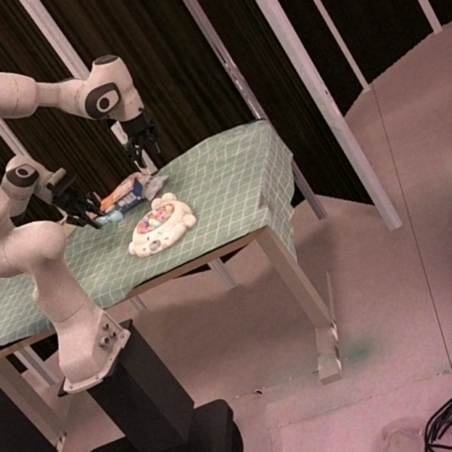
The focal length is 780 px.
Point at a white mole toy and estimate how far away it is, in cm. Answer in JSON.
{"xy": [164, 235], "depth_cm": 223.5}
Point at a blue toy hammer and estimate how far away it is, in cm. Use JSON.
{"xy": [117, 215], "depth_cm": 229.3}
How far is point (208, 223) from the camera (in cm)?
221.4
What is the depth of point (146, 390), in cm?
195.5
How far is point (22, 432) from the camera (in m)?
2.24
